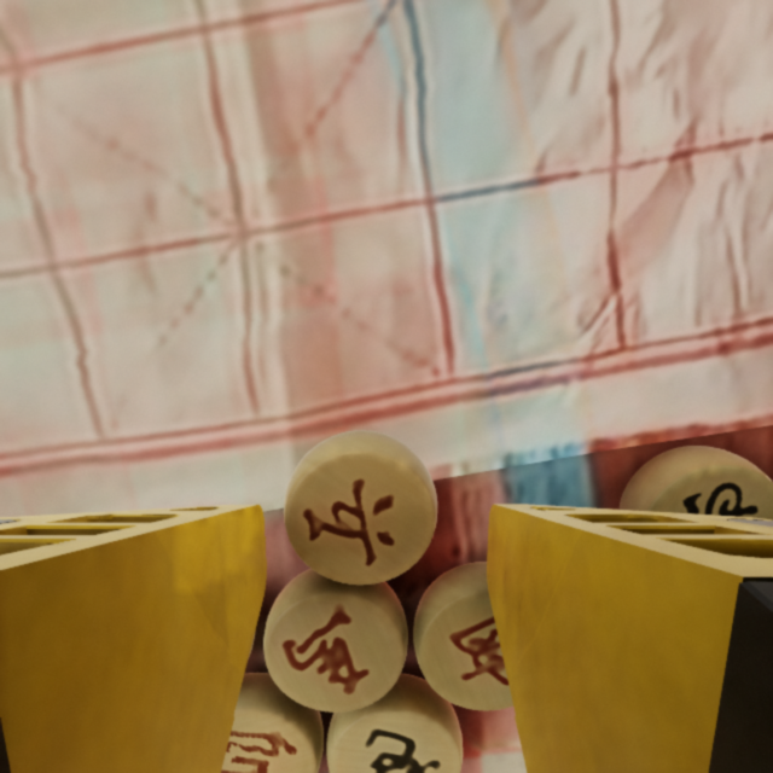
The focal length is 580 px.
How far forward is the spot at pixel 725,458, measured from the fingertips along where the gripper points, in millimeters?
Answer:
7 millimeters
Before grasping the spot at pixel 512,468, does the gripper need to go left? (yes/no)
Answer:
no
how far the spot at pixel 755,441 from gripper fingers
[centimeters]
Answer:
7.1 centimeters
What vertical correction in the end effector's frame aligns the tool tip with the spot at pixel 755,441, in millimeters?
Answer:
12 millimeters up
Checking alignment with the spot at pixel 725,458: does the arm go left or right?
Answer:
right
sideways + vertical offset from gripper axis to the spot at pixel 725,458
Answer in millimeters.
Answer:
58 millimeters to the right, 12 millimeters up
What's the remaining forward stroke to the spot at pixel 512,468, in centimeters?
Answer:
1.5 centimeters
